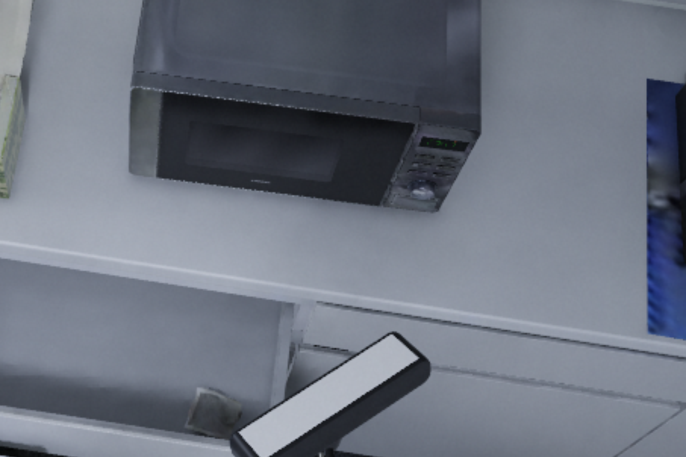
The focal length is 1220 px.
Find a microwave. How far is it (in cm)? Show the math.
Position in the image: (336, 103)
Edge pixels: (136, 41), (481, 85)
Size in the image = √((481 - 136)² + (85 - 41)²) = 348 px
Real size ≈ 43.7 cm
Distance from the camera = focal length · real size / size in the image = 1220 · 43.7 / 348 = 153.2 cm
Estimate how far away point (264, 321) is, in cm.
184.0
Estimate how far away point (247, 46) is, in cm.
153.6
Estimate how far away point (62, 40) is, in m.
1.832
